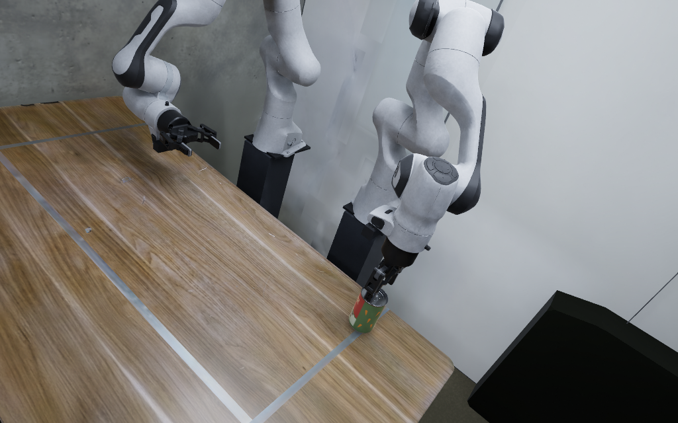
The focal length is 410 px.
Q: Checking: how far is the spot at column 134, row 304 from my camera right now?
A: Depth: 0.863 m.
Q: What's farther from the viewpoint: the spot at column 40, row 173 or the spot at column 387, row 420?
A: The farther one is the spot at column 40, row 173.
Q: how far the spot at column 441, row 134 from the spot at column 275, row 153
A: roughly 0.657 m
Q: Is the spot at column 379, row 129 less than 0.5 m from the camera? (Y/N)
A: N.
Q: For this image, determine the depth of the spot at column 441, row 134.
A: It's about 1.133 m away.
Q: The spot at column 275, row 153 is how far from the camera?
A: About 1.534 m from the camera.
